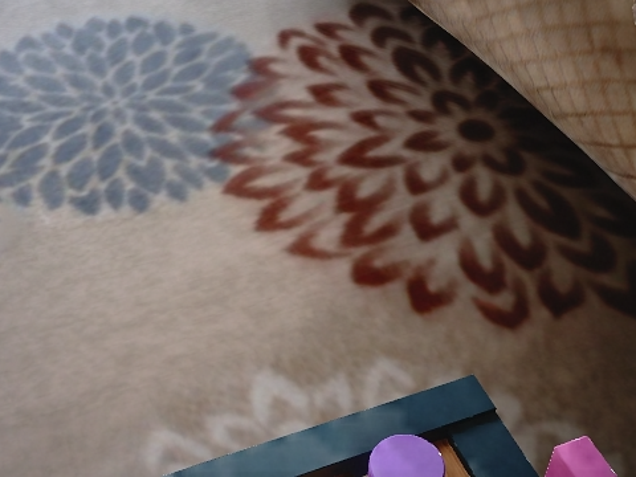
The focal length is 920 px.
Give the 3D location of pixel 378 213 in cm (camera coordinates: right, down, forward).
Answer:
(5.9, -2.4, 90.4)

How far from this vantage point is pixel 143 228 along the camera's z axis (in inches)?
34.69

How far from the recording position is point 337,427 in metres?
0.314

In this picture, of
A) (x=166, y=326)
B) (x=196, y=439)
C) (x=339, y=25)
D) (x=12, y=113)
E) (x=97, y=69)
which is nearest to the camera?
(x=196, y=439)

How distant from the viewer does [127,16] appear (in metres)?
1.178

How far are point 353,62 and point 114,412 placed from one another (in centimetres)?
55.7

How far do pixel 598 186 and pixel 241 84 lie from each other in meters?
0.415

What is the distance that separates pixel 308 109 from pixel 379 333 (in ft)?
1.113

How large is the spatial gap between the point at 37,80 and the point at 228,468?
859mm

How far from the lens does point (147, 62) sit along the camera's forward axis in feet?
3.601

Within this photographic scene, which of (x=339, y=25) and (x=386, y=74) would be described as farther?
(x=339, y=25)

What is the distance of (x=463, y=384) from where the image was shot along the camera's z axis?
0.328 meters

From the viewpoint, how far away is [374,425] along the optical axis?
1.031 feet

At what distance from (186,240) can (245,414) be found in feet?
0.692

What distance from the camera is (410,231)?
88.6 centimetres

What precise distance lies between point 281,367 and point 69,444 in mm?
176

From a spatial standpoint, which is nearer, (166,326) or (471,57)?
(166,326)

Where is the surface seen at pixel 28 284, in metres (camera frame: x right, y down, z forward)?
(-0.258, 0.041, 0.824)

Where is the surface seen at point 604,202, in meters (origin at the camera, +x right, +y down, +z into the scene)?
(0.289, -0.037, 0.925)

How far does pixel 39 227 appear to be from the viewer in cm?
87.9

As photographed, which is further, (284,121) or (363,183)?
(284,121)

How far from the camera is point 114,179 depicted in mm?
935

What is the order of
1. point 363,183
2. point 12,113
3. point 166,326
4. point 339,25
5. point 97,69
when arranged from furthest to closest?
point 339,25, point 97,69, point 12,113, point 363,183, point 166,326
